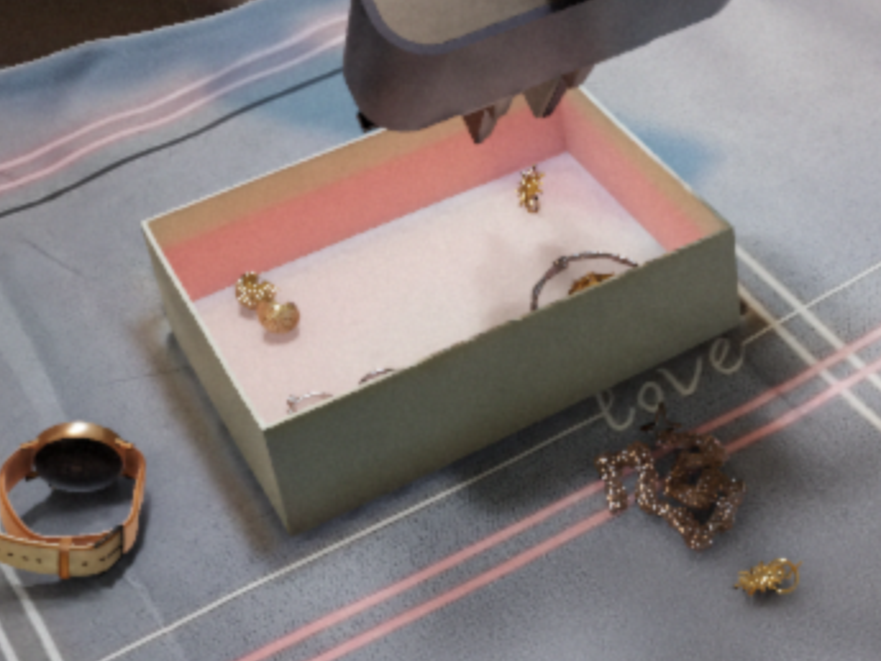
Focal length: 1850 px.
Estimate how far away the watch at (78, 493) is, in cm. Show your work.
Physical size ≈ 6.3 cm
Edge pixels: (7, 564), (129, 443)
Size in pixels = sqrt((129 - 7)^2 + (564 - 443)^2) = 172 px
Distance from the camera = focal length * physical size / size in pixels = 1850 * 6.3 / 172 = 67.8 cm
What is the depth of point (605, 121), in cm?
80.7
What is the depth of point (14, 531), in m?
0.692
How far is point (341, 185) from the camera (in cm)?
81.7
